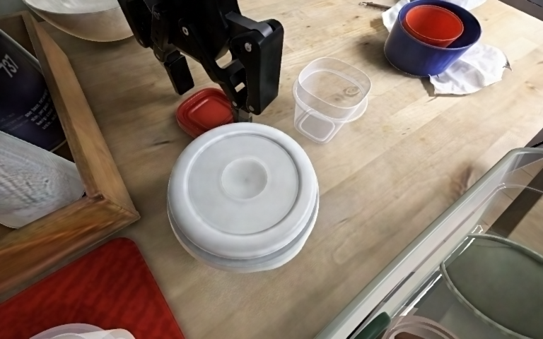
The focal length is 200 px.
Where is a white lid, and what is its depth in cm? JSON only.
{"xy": [234, 223], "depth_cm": 10.2}
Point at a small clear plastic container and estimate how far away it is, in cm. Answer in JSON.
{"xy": [318, 102], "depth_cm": 17.6}
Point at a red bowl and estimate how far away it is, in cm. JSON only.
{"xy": [438, 18], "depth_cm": 29.3}
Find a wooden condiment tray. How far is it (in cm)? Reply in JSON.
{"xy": [86, 217], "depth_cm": 13.7}
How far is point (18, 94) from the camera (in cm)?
15.4
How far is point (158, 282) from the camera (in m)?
0.16
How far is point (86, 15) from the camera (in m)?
0.23
